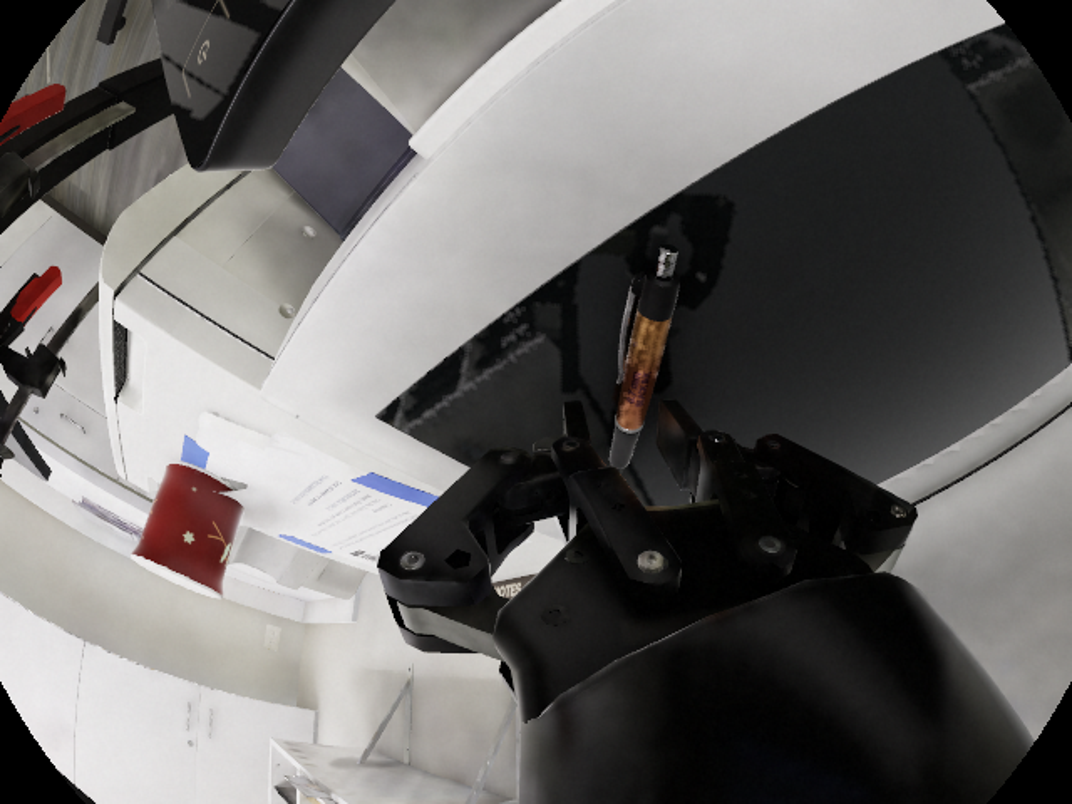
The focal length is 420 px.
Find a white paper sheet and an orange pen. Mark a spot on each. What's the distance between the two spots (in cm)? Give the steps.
White paper sheet: pixel (332, 521), depth ≈ 33.1 cm
Orange pen: pixel (662, 282), depth ≈ 11.6 cm
Gap across the image ≈ 26.2 cm
Depth gap = 33.1 - 11.6 = 21.5 cm
Straight-line distance = √(gap across the image² + depth gap²) = √(26.2² + 21.5²) = 33.9 cm
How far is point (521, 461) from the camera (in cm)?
11.6
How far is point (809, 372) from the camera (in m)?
0.158
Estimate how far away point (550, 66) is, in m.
0.077
